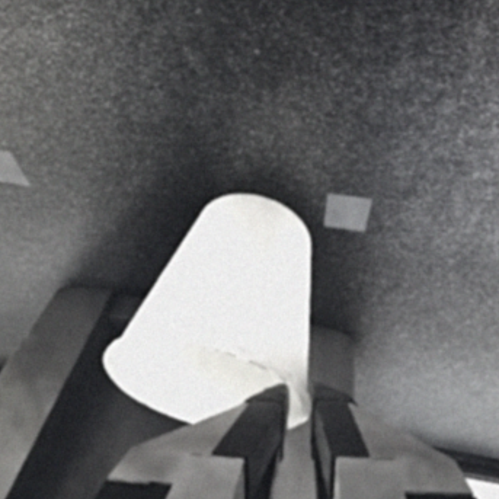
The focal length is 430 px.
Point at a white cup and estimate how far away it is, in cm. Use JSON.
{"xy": [232, 332], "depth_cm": 13.3}
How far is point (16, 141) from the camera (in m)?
0.197
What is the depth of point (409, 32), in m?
0.132
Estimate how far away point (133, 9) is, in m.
0.141
